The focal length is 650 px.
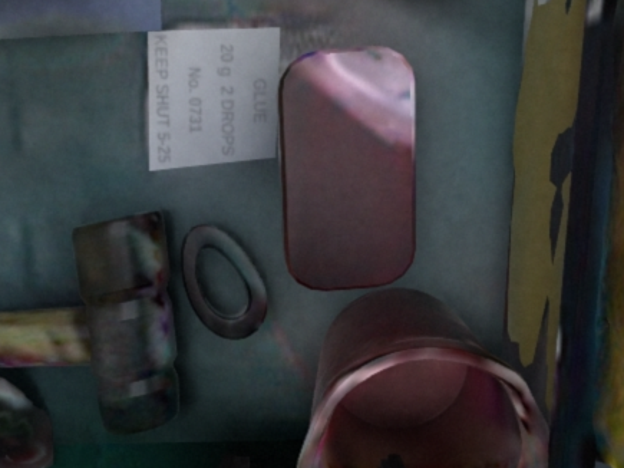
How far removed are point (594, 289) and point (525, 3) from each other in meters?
0.120

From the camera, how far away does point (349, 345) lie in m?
0.214

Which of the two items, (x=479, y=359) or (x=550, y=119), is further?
(x=550, y=119)

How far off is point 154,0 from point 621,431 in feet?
0.672

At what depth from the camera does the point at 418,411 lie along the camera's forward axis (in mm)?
266

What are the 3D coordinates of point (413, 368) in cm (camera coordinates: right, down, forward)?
(4.1, 5.5, 26.3)

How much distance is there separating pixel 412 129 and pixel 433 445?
4.85 inches

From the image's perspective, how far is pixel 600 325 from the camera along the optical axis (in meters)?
0.169

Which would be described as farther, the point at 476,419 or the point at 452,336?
the point at 476,419

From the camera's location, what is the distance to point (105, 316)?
0.231 m

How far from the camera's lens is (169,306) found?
0.241 meters

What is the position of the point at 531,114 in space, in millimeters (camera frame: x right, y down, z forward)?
(76, -41, 225)

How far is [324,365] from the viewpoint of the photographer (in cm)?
22.1

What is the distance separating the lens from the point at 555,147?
206mm

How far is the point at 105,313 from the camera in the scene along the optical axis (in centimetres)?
23.1

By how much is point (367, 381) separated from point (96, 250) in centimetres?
11.8

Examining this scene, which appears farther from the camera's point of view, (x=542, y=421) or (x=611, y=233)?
(x=542, y=421)
